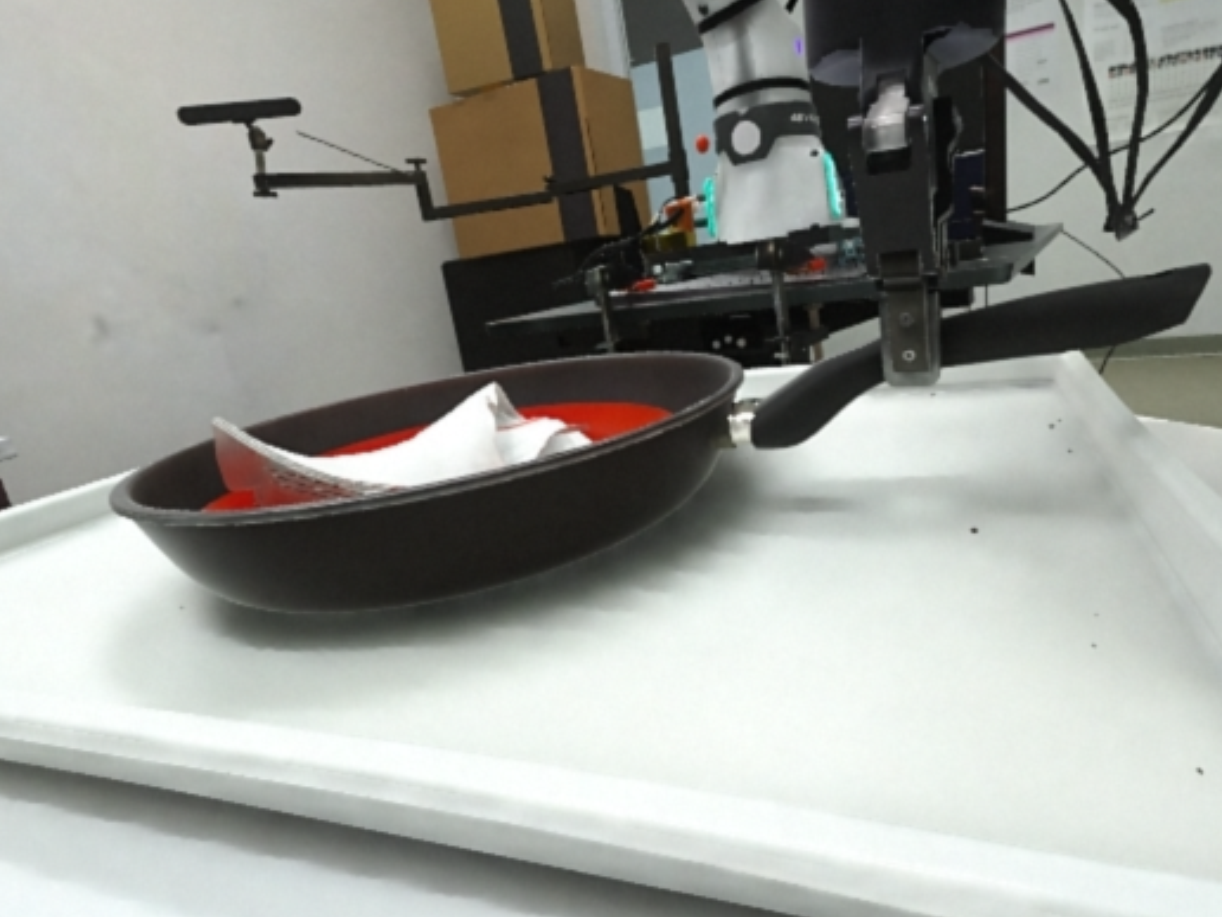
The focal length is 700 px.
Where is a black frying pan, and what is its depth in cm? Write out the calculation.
Position in the image: (493, 527)
Opposite edges: (156, 546), (845, 408)
Size in pixels = √((845 - 156)² + (546 - 408)²) = 703 px
Real size ≈ 27.6 cm
Depth = focal length × real size / size in pixels = 700 × 27.6 / 703 = 27.5 cm
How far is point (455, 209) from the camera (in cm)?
134.6
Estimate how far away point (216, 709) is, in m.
0.230
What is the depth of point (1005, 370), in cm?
48.7
